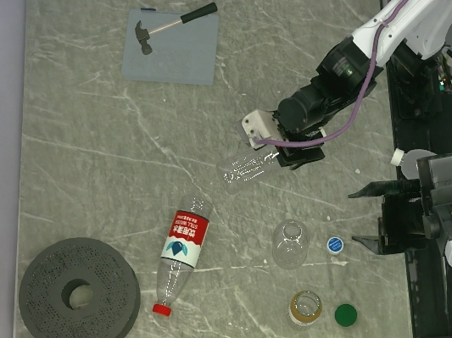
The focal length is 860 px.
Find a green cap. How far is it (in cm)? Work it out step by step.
Location: (343, 318)
Edges: (334, 315), (357, 315)
Apparent size = 357 − 334 = 23 px
Physical size ≈ 4.1 cm
Distance from the camera = focal length × physical size / apparent size = 860 × 4.1 / 23 = 153.3 cm
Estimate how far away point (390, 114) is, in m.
1.64
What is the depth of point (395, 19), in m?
1.28
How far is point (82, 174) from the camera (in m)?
1.60
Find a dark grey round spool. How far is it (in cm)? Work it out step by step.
Location: (99, 265)
Edges: (19, 288), (139, 288)
Apparent size = 139 − 19 = 120 px
Physical size ≈ 20.7 cm
Distance from the camera = focal length × physical size / apparent size = 860 × 20.7 / 120 = 148.3 cm
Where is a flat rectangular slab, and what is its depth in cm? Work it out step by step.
Location: (173, 63)
Edges: (124, 42), (216, 51)
Apparent size = √((216 − 124)² + (51 − 42)²) = 92 px
Physical size ≈ 17.7 cm
Distance from the camera = focal length × physical size / apparent size = 860 × 17.7 / 92 = 165.5 cm
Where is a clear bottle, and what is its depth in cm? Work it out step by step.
Location: (194, 209)
Edges: (162, 306), (199, 196)
Apparent size = √((199 − 162)² + (306 − 196)²) = 116 px
Physical size ≈ 20.3 cm
Distance from the camera = focal length × physical size / apparent size = 860 × 20.3 / 116 = 150.5 cm
